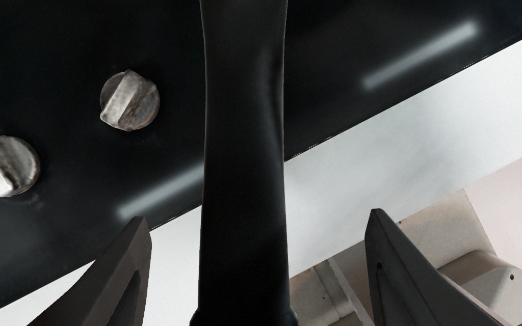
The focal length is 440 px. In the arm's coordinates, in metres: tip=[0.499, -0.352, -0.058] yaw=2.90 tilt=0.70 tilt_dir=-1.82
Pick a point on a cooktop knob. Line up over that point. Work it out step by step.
Cooktop knob: at (137, 97)
Going straight down, the gripper lands at: (257, 217)
Offset right in the image ≈ -0.076 m
Offset up in the image ≈ 0.050 m
Image right, in the arm's axes = (cos(yaw), sin(yaw)) = (cos(2.90), sin(2.90)) = (-0.971, 0.239)
Image up, in the arm's axes = (-sin(yaw), cos(yaw)) = (-0.239, -0.971)
Move = offset right × image right + offset up × image up = -0.076 × (-0.971, 0.239) + 0.050 × (-0.239, -0.971) = (0.062, -0.067) m
Goal = tip + move = (0.499, -0.352) + (0.062, -0.067) = (0.561, -0.419) m
Distance to move = √(0.062² + (-0.067)²) = 0.091 m
Lined up already (within 0.02 m)? 0.091 ≥ 0.02, so no
